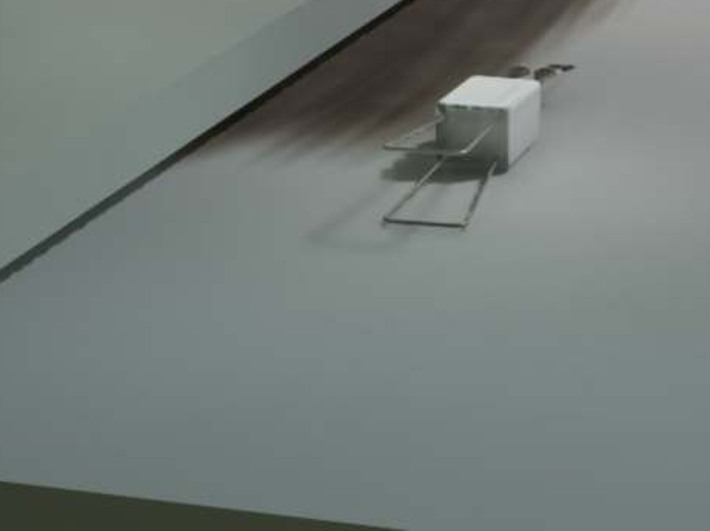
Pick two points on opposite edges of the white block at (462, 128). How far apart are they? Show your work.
Physical size ≈ 2.3 cm
Edge pixels: (436, 106), (508, 166)
Apparent size = √((508 - 436)² + (166 - 106)²) = 94 px
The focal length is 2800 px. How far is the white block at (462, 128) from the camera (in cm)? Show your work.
Distance = focal length · physical size / apparent size = 2800 · 2.3 / 94 = 68.5 cm
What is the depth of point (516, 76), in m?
0.746
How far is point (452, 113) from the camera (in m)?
0.693
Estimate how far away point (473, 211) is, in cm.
65.4
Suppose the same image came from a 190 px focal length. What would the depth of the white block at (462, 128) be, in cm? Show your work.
Distance = focal length · physical size / apparent size = 190 · 2.3 / 94 = 4.6 cm
